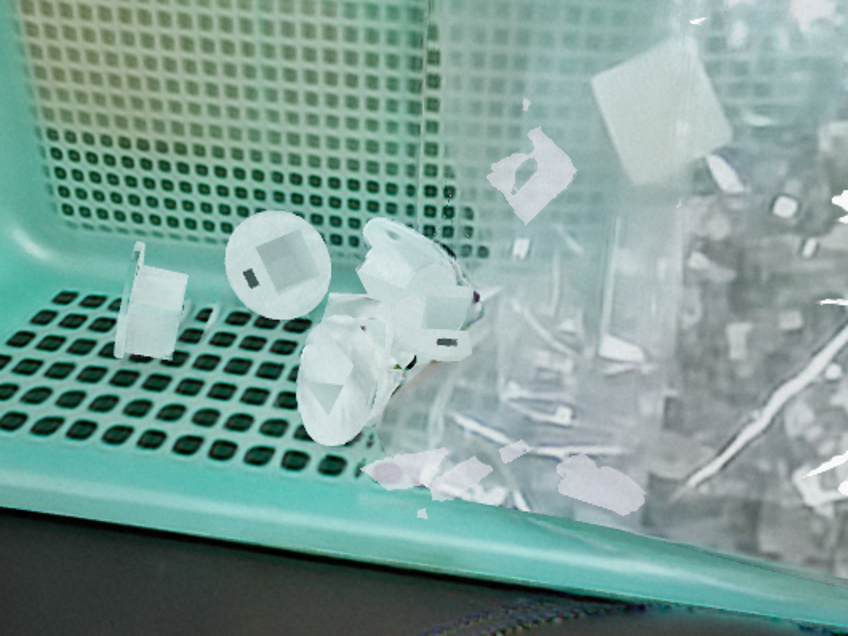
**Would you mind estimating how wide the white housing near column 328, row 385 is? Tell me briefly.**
Somewhere near 3.2 cm.

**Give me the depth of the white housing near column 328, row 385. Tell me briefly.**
Around 21.3 cm.

